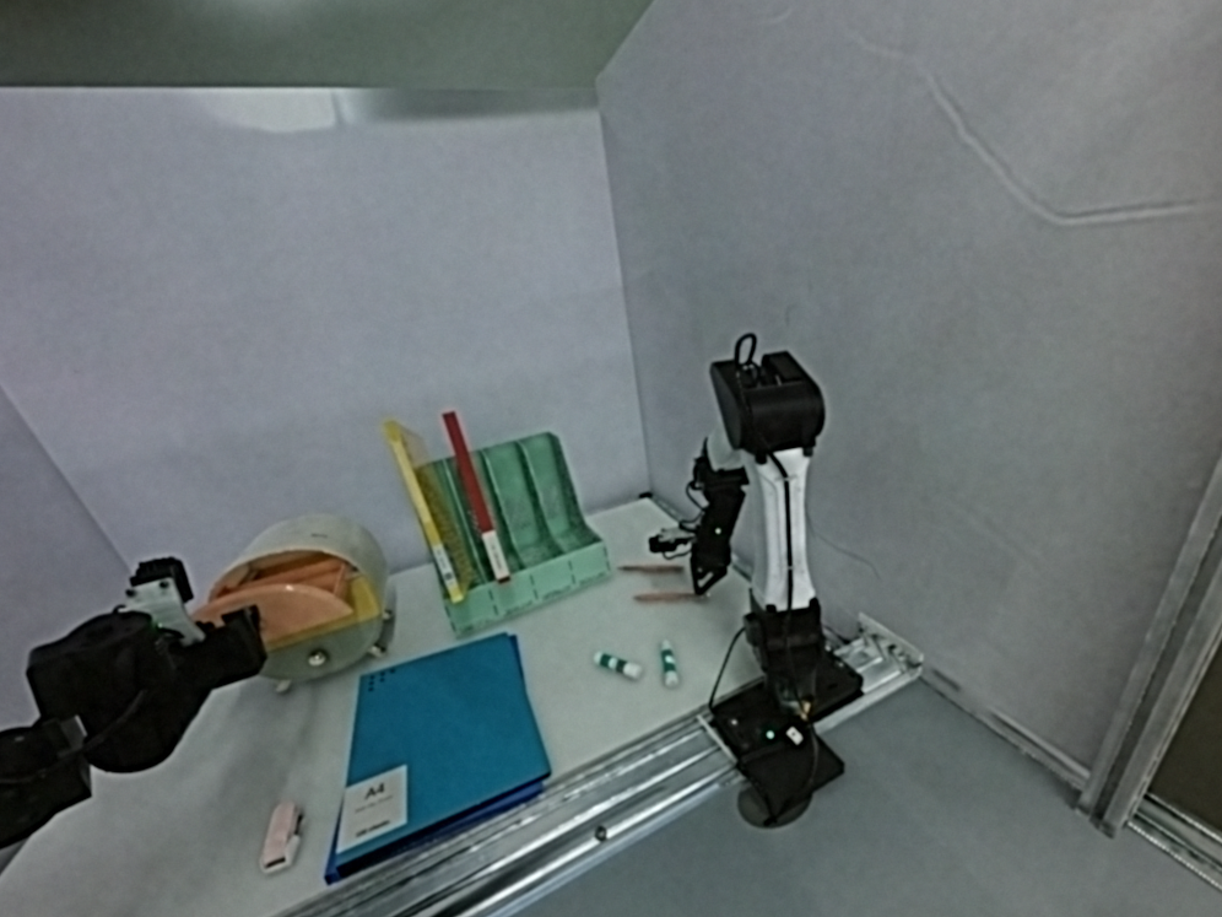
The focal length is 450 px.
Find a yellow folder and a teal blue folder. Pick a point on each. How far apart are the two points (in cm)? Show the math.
Yellow folder: at (442, 543), depth ≈ 76.0 cm
Teal blue folder: at (463, 719), depth ≈ 65.0 cm
Gap across the image ≈ 25.3 cm
Depth gap = 76.0 − 65.0 = 11.0 cm
Total distance = √(gap across the image² + depth gap²) = √(25.3² + 11.0²) = 27.6 cm
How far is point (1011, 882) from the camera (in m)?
0.418
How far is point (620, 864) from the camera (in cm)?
47.4
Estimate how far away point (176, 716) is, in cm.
38.9
